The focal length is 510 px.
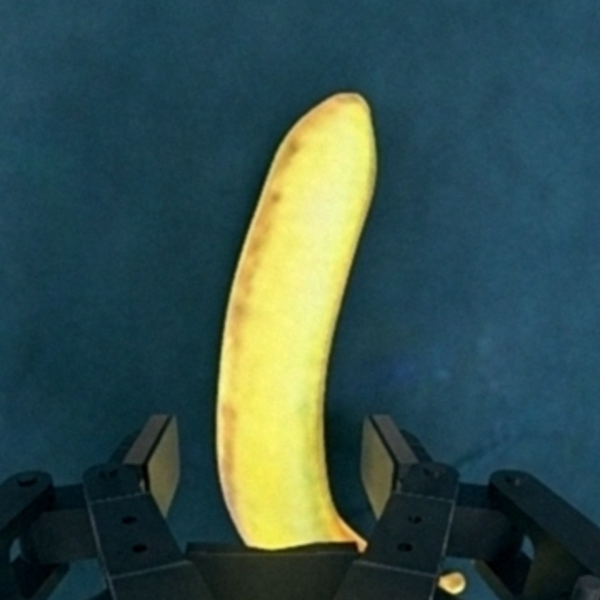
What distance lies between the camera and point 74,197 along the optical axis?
0.524 feet

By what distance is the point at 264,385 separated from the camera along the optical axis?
138 mm

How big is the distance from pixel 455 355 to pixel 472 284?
0.026m

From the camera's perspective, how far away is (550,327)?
0.573ft

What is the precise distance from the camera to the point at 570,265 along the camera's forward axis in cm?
17.2

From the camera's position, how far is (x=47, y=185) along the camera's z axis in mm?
158

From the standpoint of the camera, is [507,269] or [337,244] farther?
[507,269]

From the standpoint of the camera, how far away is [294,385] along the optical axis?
0.140 meters

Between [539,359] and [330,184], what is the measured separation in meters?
0.105

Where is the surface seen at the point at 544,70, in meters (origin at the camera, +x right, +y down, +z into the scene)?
(0.088, -0.087, 0.161)

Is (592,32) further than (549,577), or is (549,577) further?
(592,32)

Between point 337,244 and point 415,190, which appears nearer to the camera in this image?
point 337,244

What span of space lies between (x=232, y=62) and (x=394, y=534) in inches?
5.77

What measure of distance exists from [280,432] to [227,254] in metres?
0.061

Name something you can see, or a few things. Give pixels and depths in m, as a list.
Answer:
- yellow banana (277, 497): 0.142 m

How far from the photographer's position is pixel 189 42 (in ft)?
0.507

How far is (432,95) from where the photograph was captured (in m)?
0.161

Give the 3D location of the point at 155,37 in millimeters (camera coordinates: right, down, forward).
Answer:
(-47, -90, 153)
